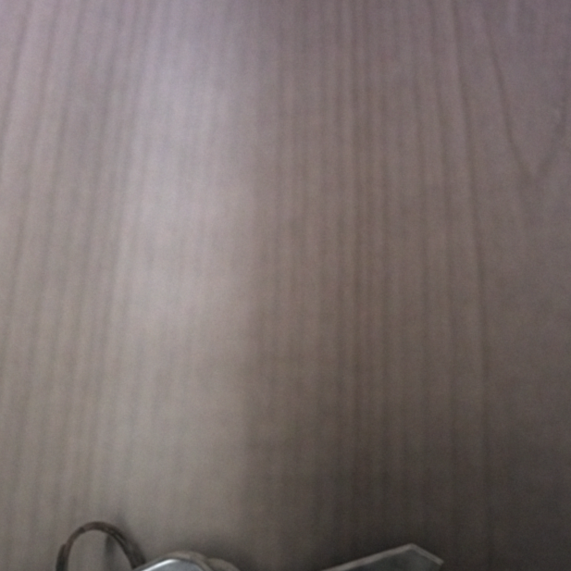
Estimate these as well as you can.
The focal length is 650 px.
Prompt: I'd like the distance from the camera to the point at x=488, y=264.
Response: About 4.3 inches.

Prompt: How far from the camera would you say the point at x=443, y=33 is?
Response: About 4.6 inches.

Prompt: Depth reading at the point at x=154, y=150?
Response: About 4.5 inches.

